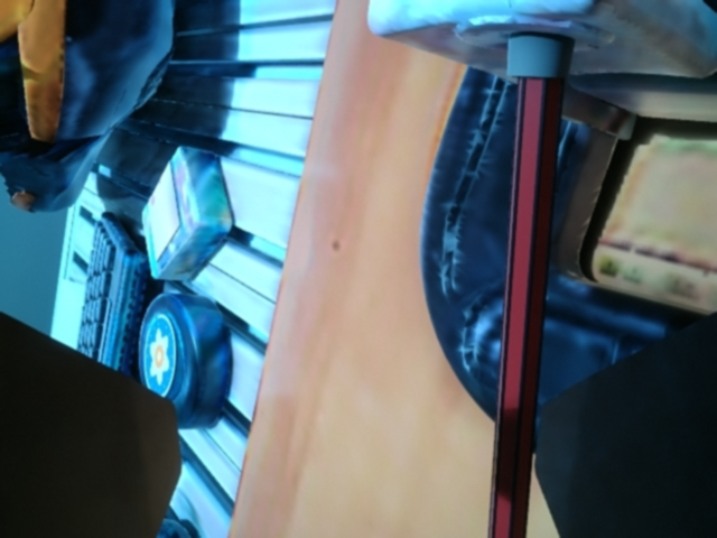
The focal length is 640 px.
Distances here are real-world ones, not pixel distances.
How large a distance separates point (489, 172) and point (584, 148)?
29 mm

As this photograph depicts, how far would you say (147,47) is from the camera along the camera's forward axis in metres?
0.35

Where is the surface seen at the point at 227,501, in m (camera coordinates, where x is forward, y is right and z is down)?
(0.355, -0.072, 0.129)

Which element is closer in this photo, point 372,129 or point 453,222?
point 453,222

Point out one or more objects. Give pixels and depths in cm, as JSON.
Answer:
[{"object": "small box", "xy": [204, 219], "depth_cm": 34.0}]

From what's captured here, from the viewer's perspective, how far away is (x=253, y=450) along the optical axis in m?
0.31

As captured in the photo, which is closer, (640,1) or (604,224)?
(640,1)

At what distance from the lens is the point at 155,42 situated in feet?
1.17

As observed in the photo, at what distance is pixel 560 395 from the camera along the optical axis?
0.265ft

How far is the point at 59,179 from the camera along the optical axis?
0.37 metres

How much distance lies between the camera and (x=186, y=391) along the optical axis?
1.123 ft

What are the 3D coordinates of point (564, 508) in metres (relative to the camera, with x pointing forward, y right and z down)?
(0.079, 0.025, 0.030)

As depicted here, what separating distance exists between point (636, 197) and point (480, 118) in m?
0.05

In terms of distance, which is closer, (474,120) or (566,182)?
(566,182)

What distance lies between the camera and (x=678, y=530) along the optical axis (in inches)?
2.11

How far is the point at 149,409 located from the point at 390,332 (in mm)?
161

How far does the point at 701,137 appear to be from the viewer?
0.15 metres
